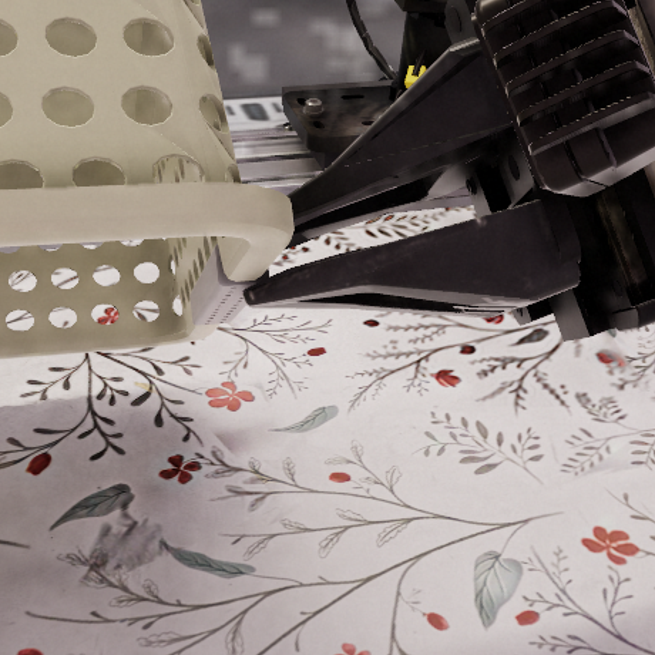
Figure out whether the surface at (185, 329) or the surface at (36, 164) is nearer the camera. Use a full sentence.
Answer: Depth-wise, of the surface at (36, 164) and the surface at (185, 329), the nearer is the surface at (36, 164).
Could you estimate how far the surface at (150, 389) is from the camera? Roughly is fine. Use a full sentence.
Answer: The distance between the camera and the surface at (150, 389) comes out to 39 centimetres.
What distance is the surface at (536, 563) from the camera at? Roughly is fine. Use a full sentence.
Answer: The surface at (536, 563) has a depth from the camera of 32 centimetres.
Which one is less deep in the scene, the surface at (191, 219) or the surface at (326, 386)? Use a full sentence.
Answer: Depth-wise, of the surface at (191, 219) and the surface at (326, 386), the nearer is the surface at (191, 219).
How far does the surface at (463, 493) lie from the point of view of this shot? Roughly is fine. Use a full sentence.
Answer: From the viewpoint of this photo, the surface at (463, 493) is 35 centimetres away.
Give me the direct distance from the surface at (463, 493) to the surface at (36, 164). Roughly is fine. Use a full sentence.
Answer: A straight line from the surface at (463, 493) to the surface at (36, 164) would be 22 centimetres long.
